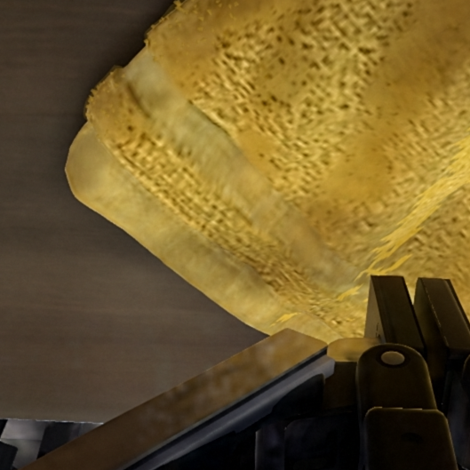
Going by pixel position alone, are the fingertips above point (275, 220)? No
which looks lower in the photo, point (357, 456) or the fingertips Point (357, 456)
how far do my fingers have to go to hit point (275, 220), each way 3 centimetres left, 0 centimetres up and 6 centimetres forward
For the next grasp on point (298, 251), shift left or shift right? Left
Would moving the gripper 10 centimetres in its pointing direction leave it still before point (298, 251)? No
